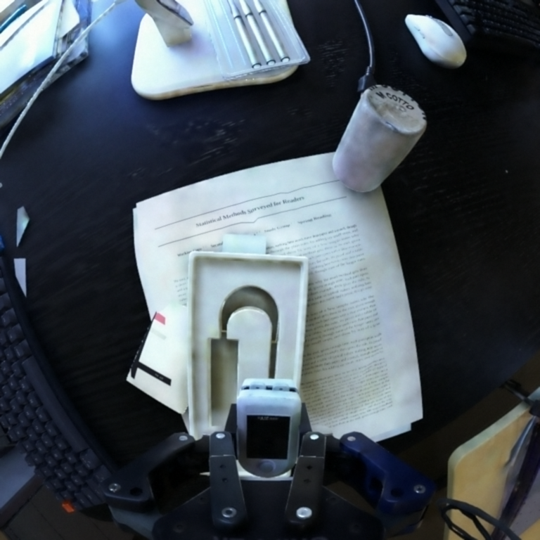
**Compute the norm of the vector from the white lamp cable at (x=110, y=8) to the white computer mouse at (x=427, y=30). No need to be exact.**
34 centimetres.

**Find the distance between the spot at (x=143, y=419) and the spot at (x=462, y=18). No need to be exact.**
64 centimetres.

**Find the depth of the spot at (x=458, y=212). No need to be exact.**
23 centimetres.

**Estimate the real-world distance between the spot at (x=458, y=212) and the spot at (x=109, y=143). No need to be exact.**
36 centimetres.

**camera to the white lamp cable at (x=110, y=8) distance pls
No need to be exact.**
15 centimetres.

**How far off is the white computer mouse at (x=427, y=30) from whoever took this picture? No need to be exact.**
21 centimetres.

